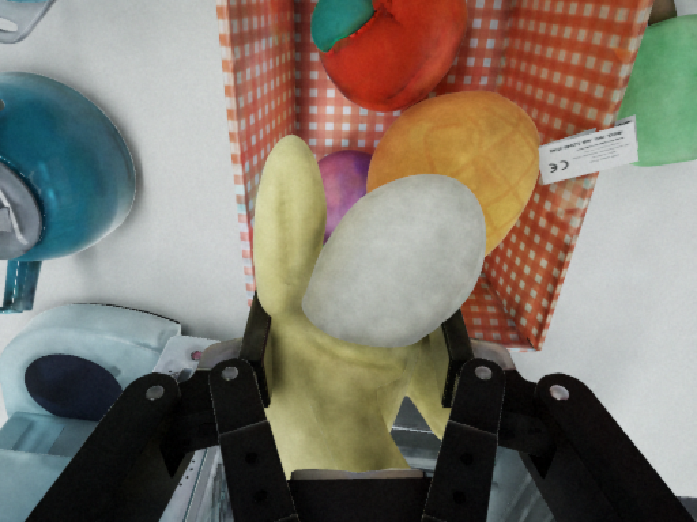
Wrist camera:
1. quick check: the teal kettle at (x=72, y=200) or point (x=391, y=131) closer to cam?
Point (x=391, y=131) is closer.
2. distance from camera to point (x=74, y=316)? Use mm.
376 millimeters or so.
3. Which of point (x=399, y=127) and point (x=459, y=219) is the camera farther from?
Farther: point (x=399, y=127)
